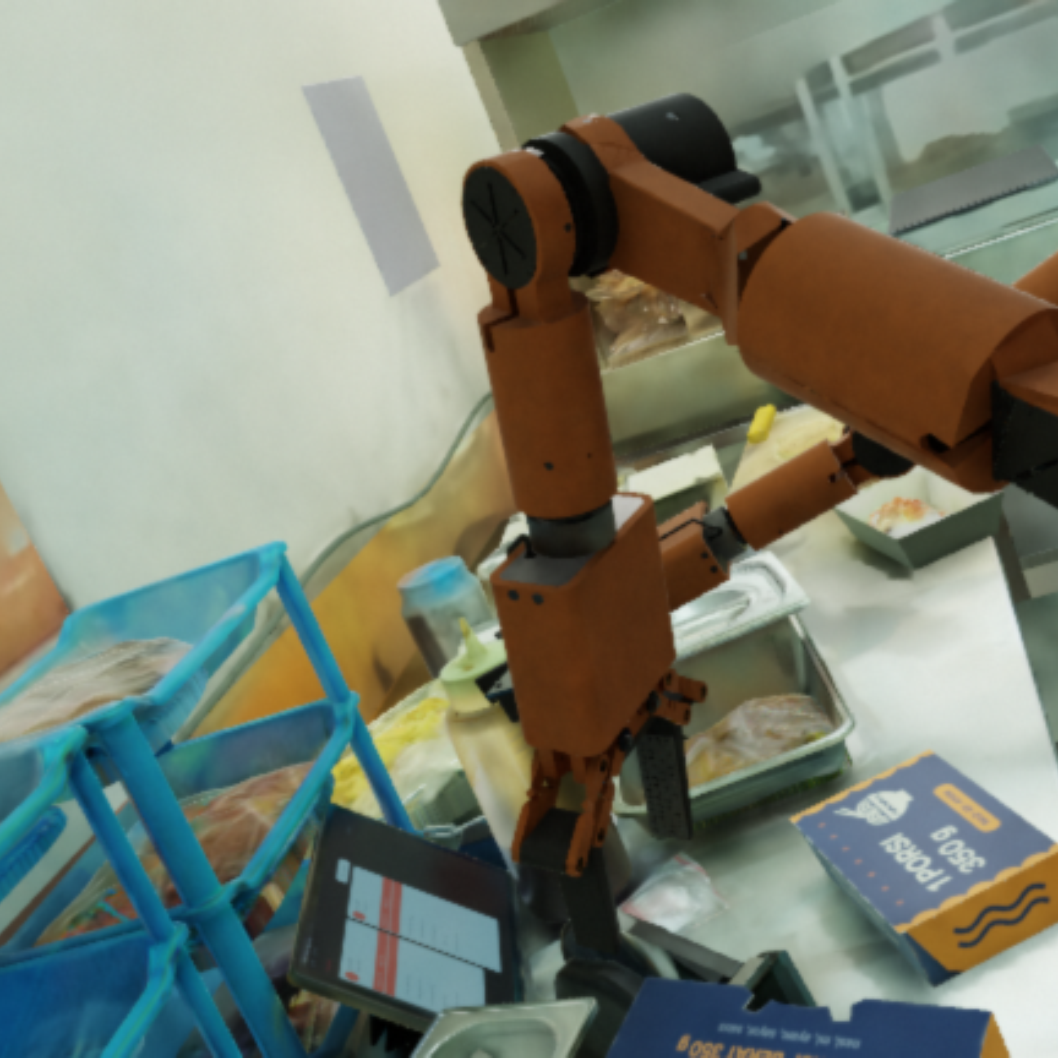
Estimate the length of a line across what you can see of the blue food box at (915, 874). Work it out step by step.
Real span ≈ 11.8 cm
Opposite edges: (857, 906), (1022, 818)
Span in pixels = sqrt((1022 - 857)^2 + (906 - 818)^2) = 187 px
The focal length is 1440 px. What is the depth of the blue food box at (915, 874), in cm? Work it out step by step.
Depth = focal length * real span / span in pixels = 1440 * 11.8 / 187 = 90.9 cm
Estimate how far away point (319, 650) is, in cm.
112.5
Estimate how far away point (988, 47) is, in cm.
252.4
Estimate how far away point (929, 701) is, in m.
1.171
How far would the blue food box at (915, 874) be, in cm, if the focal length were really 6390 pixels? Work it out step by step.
Depth = focal length * real span / span in pixels = 6390 * 11.8 / 187 = 403.2 cm
